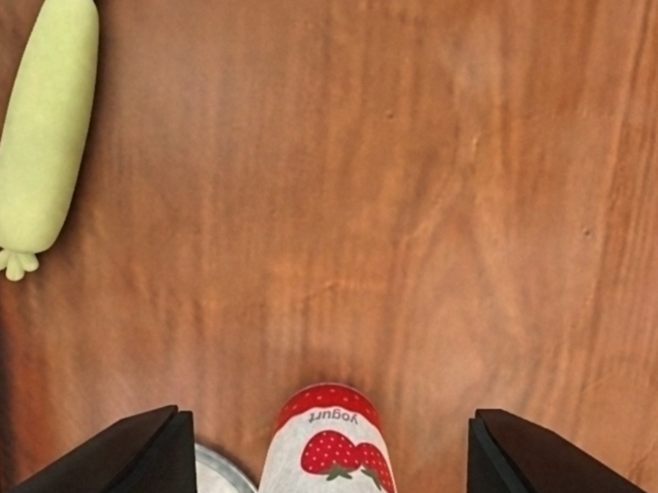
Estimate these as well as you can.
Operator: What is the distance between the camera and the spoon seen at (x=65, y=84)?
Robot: 11.3 cm.
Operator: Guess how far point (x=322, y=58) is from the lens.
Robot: 12.4 cm.
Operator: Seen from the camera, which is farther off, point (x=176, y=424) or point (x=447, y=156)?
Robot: Point (x=447, y=156).
